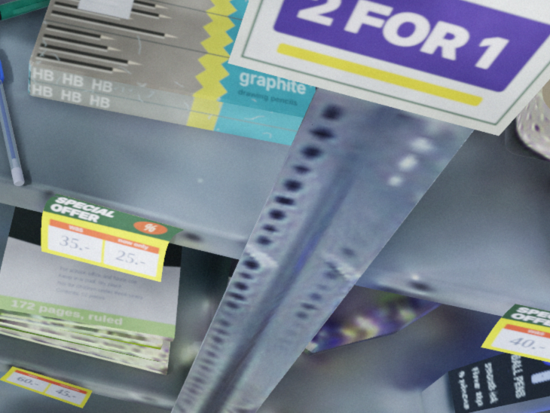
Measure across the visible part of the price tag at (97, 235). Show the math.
Physical span ≈ 9.8 cm
Edge pixels: (41, 220), (164, 254)
Apparent span = √((164 - 41)² + (254 - 220)²) = 128 px
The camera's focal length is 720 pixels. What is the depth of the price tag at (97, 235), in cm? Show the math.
Depth = focal length · physical span / apparent span = 720 · 9.8 / 128 = 55.1 cm
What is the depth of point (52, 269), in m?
0.86
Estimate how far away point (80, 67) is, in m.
0.56
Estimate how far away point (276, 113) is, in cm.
57.3
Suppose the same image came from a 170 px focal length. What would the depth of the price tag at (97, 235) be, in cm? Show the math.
Depth = focal length · physical span / apparent span = 170 · 9.8 / 128 = 13.0 cm
